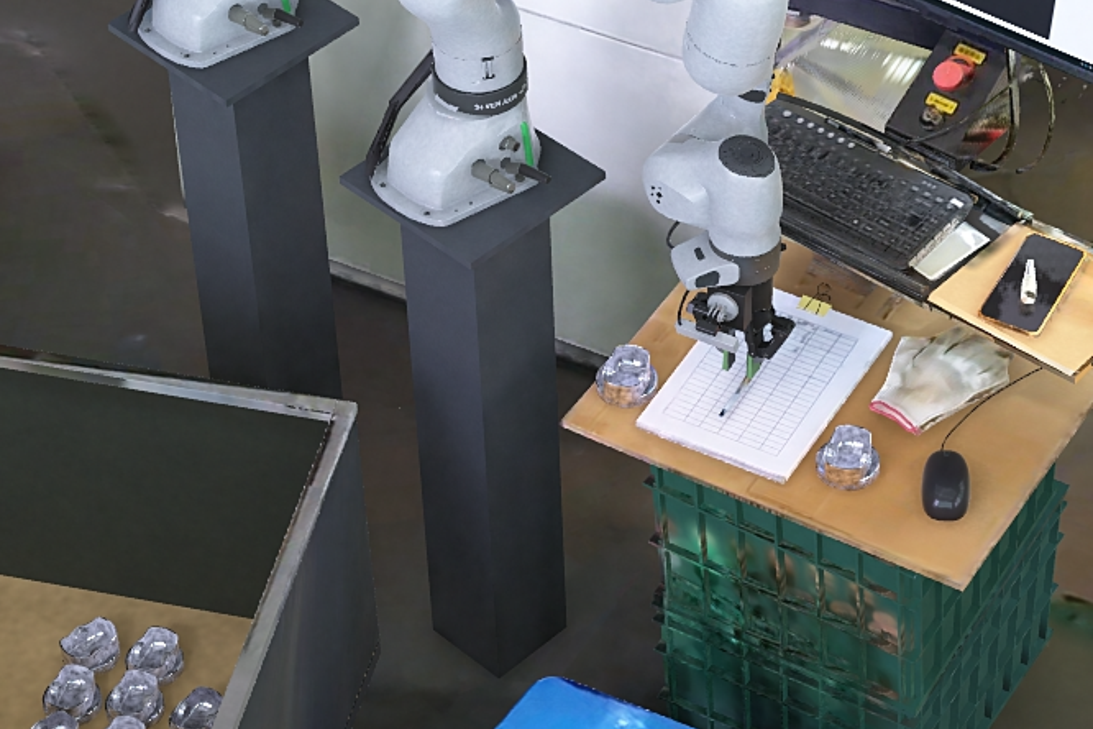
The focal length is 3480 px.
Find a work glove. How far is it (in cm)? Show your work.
Pixel: (928, 363)
Opposite edges: (893, 357), (978, 400)
Span in pixels = sqrt((978 - 893)^2 + (400 - 357)^2) = 95 px
Real span ≈ 12.5 cm
Distance = focal length * real span / span in pixels = 3480 * 12.5 / 95 = 457.9 cm
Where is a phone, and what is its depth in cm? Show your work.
Pixel: (1062, 261)
Opposite edges: (1005, 269), (1059, 301)
Span in pixels = sqrt((1059 - 1005)^2 + (301 - 269)^2) = 63 px
Real span ≈ 8.2 cm
Distance = focal length * real span / span in pixels = 3480 * 8.2 / 63 = 453.0 cm
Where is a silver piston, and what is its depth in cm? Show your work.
Pixel: (612, 378)
Opposite edges: (596, 376), (658, 376)
Span in pixels = 658 - 596 = 62 px
Real span ≈ 7.9 cm
Distance = focal length * real span / span in pixels = 3480 * 7.9 / 62 = 443.4 cm
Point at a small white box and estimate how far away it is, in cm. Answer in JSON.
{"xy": [947, 252], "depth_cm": 432.9}
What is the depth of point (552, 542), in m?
4.828
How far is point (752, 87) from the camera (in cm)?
408.9
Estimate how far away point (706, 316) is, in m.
4.270
